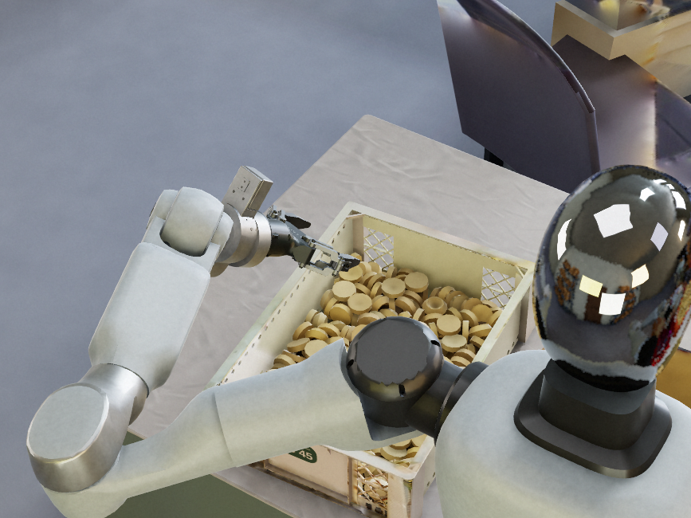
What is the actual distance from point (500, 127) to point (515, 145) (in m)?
0.051

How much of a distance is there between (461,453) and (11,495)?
1.842m

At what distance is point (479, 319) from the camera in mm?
2214

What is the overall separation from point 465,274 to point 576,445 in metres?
0.921

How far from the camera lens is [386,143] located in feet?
8.460

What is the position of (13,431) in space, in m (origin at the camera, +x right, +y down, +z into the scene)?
(-0.722, 0.375, 3.092)

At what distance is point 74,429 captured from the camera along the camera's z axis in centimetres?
145.9

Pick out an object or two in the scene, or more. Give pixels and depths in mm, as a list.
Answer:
- white plastic crate (411, 247): 2244 mm

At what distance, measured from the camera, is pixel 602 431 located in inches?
51.04

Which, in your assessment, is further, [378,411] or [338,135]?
[338,135]

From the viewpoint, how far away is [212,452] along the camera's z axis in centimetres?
147.0

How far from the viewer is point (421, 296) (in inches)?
88.71

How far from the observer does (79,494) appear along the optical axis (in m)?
1.466

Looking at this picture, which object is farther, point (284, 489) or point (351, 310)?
point (351, 310)

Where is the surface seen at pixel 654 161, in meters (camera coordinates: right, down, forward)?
(0.653, -0.206, 3.018)

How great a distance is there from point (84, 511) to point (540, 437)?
0.491 metres

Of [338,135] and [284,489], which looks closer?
[284,489]

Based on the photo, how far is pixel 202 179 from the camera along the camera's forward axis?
12.121 ft
